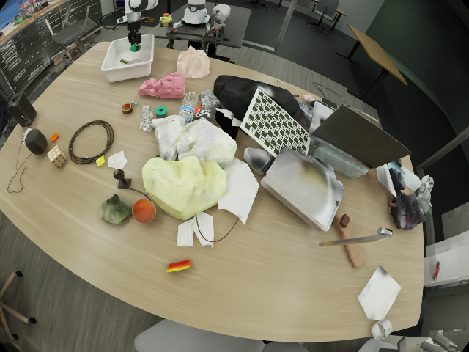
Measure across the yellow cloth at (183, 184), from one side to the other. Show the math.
Real size ≈ 18.3 cm
Edges: (183, 158), (185, 219)
Apparent size = √((185 − 183)² + (219 − 158)²) = 61 px
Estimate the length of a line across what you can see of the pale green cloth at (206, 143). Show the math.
Real size ≈ 20.8 cm
Edges: (176, 137), (236, 149)
Apparent size = √((236 − 176)² + (149 − 137)²) = 61 px
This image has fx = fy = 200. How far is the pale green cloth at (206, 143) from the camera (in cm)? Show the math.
Depth = focal length × real size ÷ apparent size = 200 × 20.8 ÷ 61 = 68.2 cm
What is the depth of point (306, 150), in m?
0.749
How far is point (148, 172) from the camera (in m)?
0.497
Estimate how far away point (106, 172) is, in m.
0.603
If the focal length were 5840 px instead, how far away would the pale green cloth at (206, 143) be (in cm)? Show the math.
Depth = focal length × real size ÷ apparent size = 5840 × 20.8 ÷ 61 = 1991.3 cm
